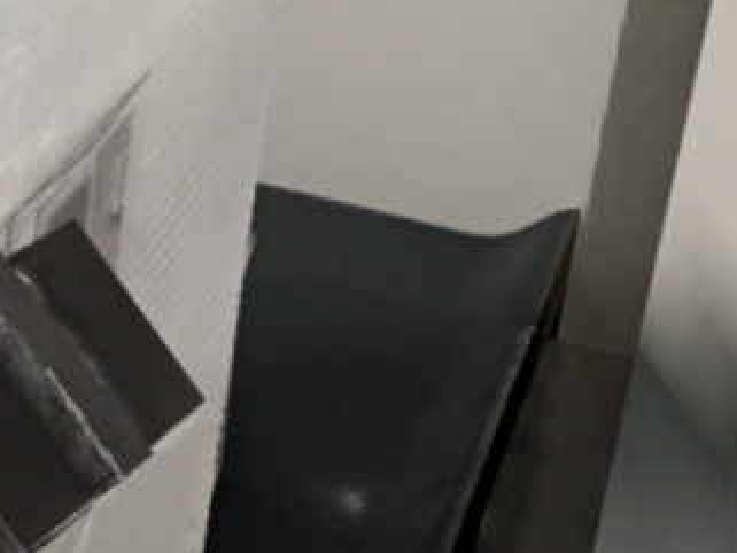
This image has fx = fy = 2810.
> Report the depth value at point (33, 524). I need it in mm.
roughly 593 mm
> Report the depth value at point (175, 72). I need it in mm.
roughly 806 mm
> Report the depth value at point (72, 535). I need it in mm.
roughly 844 mm
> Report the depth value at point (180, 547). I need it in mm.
roughly 991 mm
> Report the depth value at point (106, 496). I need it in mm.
roughly 875 mm
